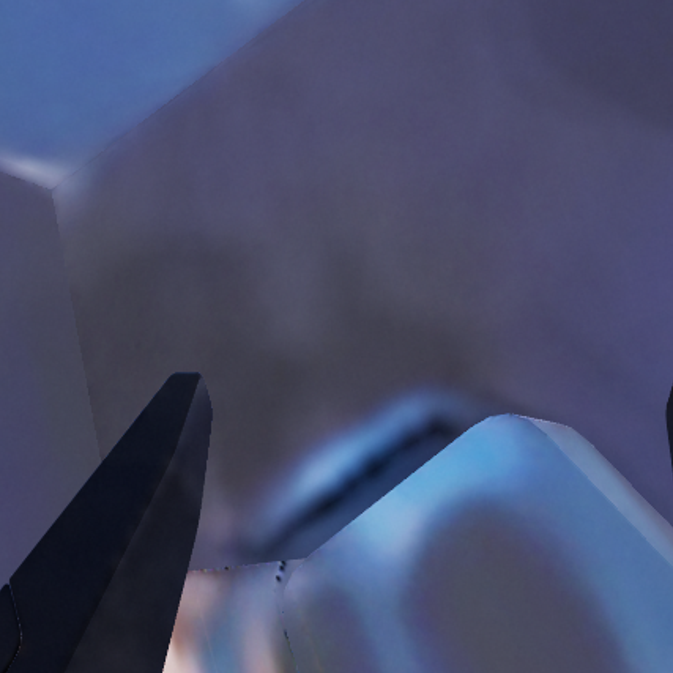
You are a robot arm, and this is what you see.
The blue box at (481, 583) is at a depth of three hundred thirty-one millimetres.
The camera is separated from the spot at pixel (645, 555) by two hundred ninety-nine millimetres.
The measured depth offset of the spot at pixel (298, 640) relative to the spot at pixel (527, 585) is fifty millimetres.
